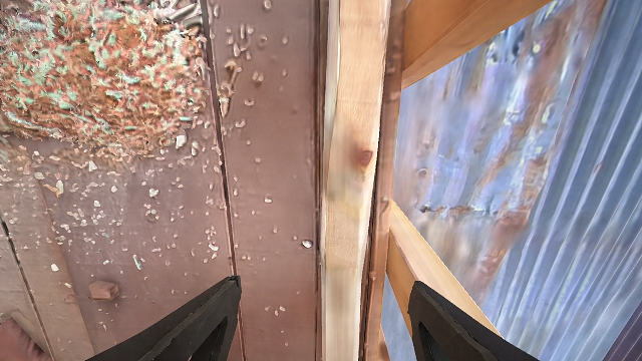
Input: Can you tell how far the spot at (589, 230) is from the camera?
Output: 85.9 centimeters
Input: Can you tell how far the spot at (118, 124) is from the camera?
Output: 20.9 centimeters
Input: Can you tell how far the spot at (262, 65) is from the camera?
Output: 19.6 centimeters
